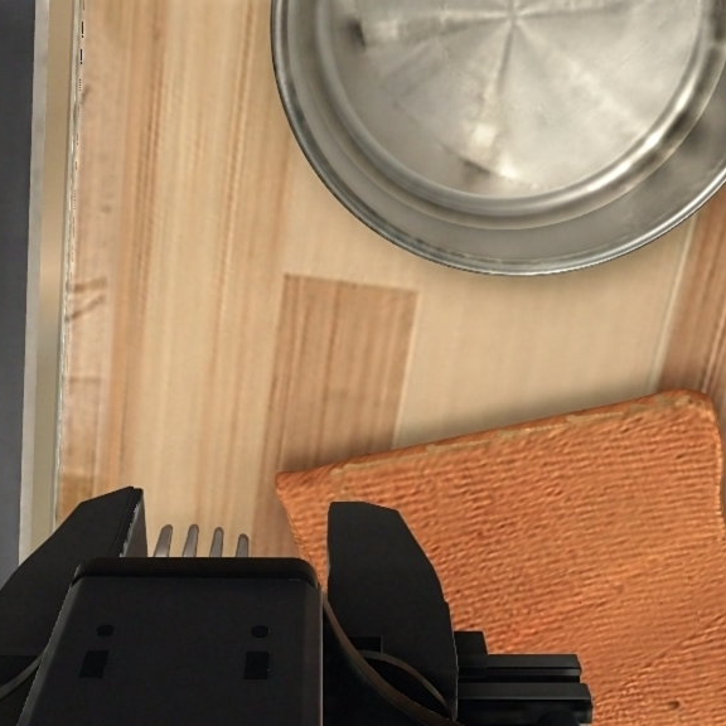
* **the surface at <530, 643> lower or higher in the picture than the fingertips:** lower
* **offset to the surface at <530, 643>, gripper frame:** 0.06 meters right; 0.07 meters down; 0.07 meters forward
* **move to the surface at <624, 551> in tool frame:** 0.09 meters right; 0.04 meters down; 0.07 meters forward
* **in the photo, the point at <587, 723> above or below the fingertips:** below
